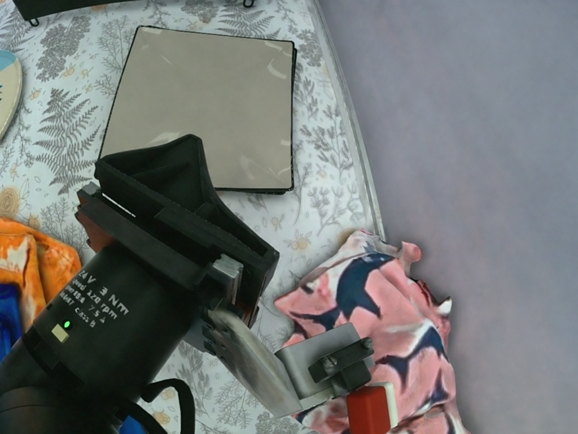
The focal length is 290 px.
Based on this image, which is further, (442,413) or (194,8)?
(194,8)

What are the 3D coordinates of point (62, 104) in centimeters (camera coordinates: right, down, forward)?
(-29.6, -14.6, 26.9)

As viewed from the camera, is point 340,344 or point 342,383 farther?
point 340,344

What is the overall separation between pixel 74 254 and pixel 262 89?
289 millimetres

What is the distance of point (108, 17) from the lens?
0.980 ft

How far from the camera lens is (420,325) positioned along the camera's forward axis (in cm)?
24.0

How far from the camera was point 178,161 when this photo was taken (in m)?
0.16

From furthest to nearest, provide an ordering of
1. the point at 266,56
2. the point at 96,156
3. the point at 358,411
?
1. the point at 266,56
2. the point at 96,156
3. the point at 358,411

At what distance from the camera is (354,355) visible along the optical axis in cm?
9.7

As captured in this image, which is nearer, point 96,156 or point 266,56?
point 96,156

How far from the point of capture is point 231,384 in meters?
0.29

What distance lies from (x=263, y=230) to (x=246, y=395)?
0.660 feet

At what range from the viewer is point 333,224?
1.165ft

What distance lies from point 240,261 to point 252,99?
0.900 feet

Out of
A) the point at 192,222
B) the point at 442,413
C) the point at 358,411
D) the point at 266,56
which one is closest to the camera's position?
the point at 358,411

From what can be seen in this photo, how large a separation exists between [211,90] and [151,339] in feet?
0.99

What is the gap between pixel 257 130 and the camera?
0.32 m

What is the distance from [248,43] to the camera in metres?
0.33

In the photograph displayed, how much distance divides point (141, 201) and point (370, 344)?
0.11 meters

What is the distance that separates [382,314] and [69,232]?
1.167ft

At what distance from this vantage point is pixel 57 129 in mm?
264

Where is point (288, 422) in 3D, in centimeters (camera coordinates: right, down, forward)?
(-0.1, 26.1, 29.8)

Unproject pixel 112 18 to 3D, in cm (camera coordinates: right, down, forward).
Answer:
(-27.0, -30.3, 30.1)
